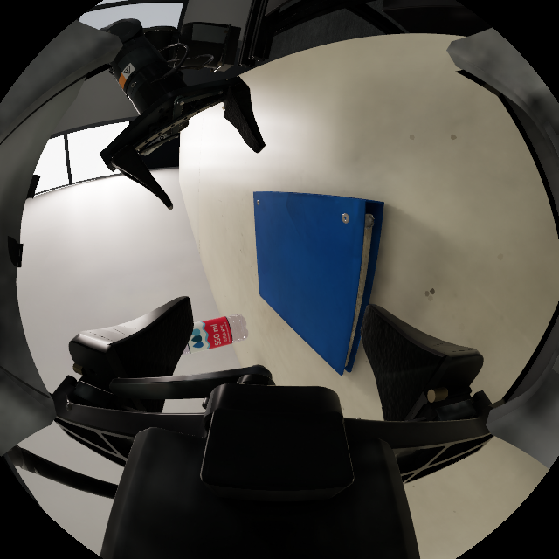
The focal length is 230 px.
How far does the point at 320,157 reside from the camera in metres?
0.185

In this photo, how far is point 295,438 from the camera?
2.4cm

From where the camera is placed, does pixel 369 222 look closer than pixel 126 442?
No

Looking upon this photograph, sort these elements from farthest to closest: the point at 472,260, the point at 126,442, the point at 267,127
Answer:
the point at 267,127 → the point at 472,260 → the point at 126,442

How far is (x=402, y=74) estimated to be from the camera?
9.0 cm

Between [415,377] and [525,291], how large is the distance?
0.076 m

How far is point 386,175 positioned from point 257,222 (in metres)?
0.188

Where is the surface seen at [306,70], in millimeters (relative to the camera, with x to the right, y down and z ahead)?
(28, -218, 165)

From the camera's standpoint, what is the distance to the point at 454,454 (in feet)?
0.140

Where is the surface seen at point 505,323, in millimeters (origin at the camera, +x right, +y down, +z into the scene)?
(117, 23, 75)

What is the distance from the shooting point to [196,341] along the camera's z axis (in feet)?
1.380

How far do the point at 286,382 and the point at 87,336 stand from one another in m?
0.330

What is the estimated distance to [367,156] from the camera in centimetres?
14.1

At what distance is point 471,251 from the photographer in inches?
3.57

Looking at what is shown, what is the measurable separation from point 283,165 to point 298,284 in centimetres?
14.0

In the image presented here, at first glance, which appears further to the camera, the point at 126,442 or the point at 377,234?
the point at 377,234

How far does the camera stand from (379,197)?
0.463 ft

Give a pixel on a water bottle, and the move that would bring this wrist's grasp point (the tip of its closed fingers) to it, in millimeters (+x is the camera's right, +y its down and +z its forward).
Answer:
(219, 333), offset (-121, 89, 317)

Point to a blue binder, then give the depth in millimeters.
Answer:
(298, 279), 226 millimeters
